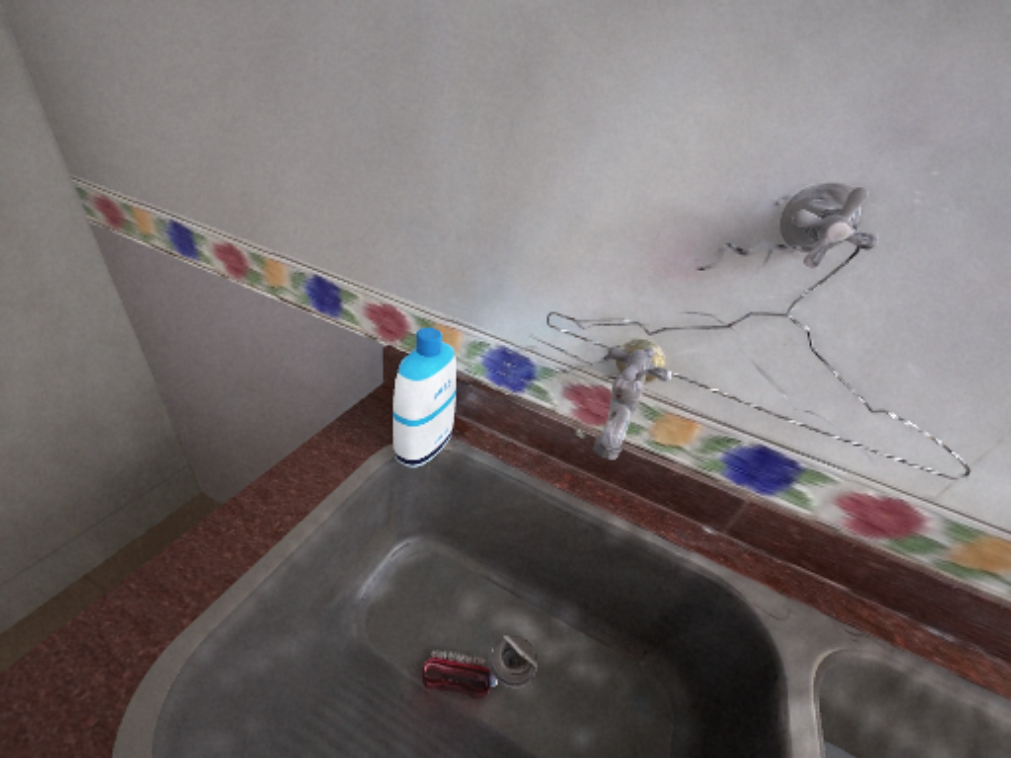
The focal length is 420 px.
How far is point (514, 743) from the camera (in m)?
0.55
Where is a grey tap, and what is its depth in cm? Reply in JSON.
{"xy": [619, 407], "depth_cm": 42.6}
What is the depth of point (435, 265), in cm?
59.6
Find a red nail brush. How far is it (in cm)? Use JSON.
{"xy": [453, 668], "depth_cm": 58.7}
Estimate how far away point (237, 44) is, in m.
0.56
